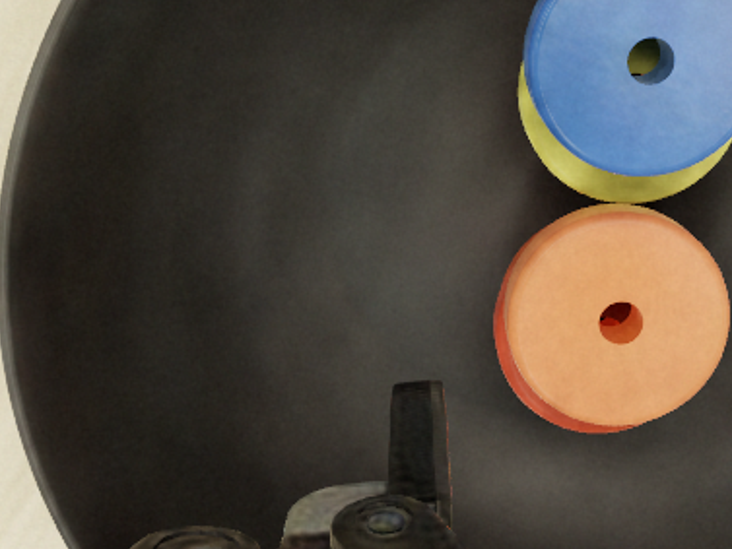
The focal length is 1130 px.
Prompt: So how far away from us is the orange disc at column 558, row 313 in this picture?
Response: Around 18.6cm.

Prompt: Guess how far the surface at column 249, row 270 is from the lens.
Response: I'd say 21.1cm.

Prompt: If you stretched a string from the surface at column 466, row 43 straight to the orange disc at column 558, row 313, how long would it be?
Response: About 5.3cm, straight-line.

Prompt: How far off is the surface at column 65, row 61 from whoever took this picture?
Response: Approximately 14.8cm.

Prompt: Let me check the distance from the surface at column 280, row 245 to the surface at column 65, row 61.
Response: Looks like 7.2cm.

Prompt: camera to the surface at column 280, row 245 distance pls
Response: I'd estimate 21.3cm.

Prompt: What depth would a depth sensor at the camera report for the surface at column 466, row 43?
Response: 20.4cm, roughly.

